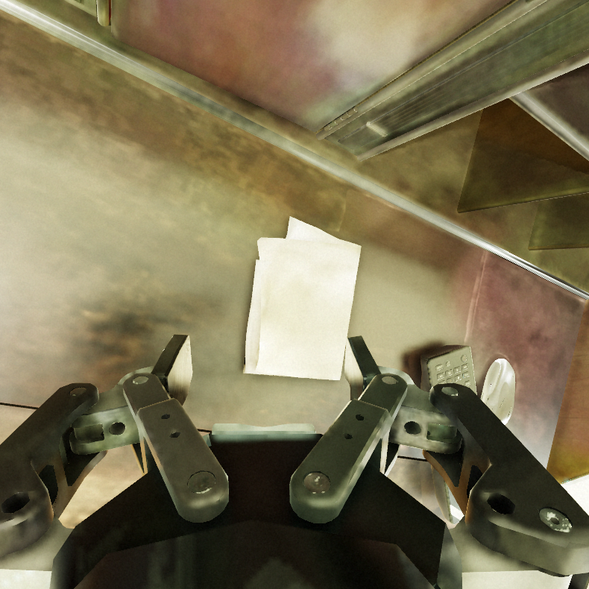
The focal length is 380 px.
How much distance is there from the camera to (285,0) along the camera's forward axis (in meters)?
0.17

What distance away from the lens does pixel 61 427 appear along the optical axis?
106 millimetres

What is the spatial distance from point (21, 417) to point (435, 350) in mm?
334

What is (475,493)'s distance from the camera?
87 mm

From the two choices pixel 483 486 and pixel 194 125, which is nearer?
pixel 483 486

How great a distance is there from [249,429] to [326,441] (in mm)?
24

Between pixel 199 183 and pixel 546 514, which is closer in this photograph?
pixel 546 514

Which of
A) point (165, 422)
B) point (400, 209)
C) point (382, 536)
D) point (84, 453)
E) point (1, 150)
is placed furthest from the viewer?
point (400, 209)

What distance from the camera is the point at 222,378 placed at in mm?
281

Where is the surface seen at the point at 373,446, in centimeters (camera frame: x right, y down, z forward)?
(2.1, 4.0, 10.0)

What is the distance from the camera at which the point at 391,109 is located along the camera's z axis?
241 millimetres

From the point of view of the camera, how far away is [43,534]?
0.266 ft

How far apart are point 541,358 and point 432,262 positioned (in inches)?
8.04

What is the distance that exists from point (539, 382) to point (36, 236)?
1.691 feet

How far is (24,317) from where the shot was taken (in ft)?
0.73

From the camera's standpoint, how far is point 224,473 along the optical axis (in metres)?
0.09

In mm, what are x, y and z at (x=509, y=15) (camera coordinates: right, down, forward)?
(87, -113, 156)

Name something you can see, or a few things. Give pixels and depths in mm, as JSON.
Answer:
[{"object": "paper napkin", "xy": [318, 309], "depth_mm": 300}]
